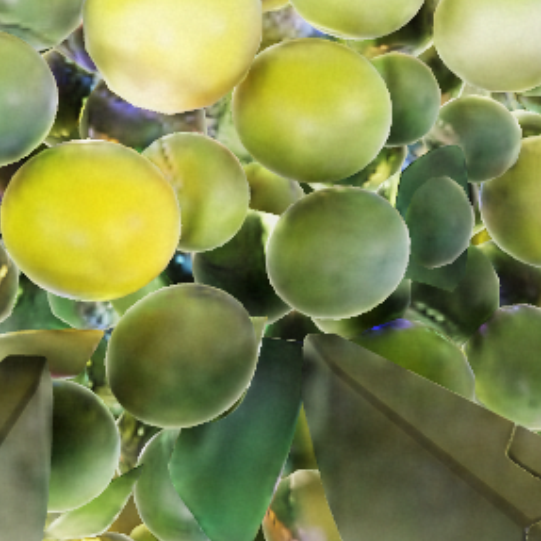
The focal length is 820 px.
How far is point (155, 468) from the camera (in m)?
0.125
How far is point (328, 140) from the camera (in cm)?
11.0
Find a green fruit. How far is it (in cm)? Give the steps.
Location: (161, 342)
Endpoints: (105, 355), (258, 355)
Apparent size = 258 - 105 = 153 px
True size ≈ 2.1 cm
Depth = focal length × true size / apparent size = 820 × 2.1 / 153 = 11.3 cm
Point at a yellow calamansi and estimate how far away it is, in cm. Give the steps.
Location: (81, 187)
Endpoints: (0, 220), (180, 220)
Apparent size = 180 - 0 = 180 px
True size ≈ 2.3 cm
Depth = focal length × true size / apparent size = 820 × 2.3 / 180 = 10.5 cm
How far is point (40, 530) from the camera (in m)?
0.094
